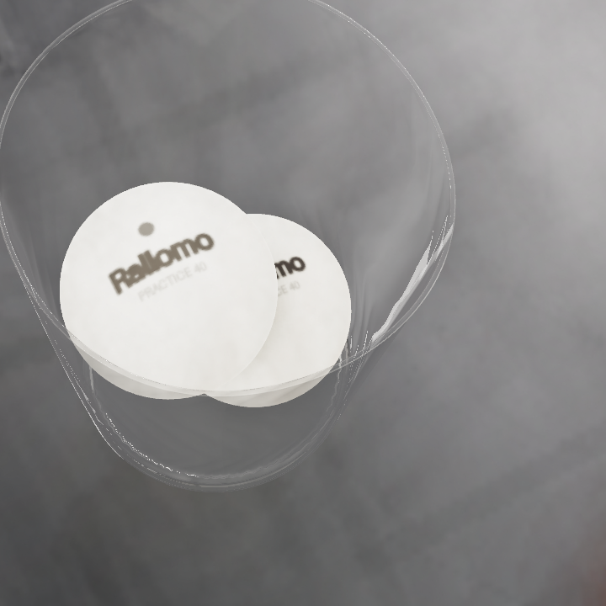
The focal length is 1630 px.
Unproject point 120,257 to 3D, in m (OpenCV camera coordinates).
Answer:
(-0.031, -0.008, 0.279)

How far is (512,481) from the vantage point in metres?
0.349

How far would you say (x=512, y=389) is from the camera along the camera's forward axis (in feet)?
1.168

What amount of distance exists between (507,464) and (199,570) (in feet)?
0.228

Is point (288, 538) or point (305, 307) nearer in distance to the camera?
point (305, 307)

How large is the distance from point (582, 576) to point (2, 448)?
0.125 m

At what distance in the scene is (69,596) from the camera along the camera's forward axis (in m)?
0.334

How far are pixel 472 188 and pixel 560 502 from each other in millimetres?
75

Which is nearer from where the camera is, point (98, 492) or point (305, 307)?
point (305, 307)

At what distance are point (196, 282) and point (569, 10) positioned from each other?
0.154 meters

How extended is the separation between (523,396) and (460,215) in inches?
1.76

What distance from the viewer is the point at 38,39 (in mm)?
379

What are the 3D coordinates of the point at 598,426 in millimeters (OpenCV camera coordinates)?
(64, 27, 354)

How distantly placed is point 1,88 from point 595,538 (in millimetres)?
166

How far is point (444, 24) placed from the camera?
38.7 cm

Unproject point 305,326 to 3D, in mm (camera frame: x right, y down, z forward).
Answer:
(0, 4, 317)

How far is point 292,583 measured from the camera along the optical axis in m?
0.338

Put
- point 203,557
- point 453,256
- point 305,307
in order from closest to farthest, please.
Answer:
point 305,307
point 203,557
point 453,256

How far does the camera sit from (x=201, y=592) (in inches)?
13.23

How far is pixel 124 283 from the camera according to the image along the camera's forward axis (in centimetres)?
27.8

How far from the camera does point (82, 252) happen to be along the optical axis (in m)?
0.285

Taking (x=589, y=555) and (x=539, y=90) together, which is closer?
(x=589, y=555)

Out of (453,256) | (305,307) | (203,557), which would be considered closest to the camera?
(305,307)
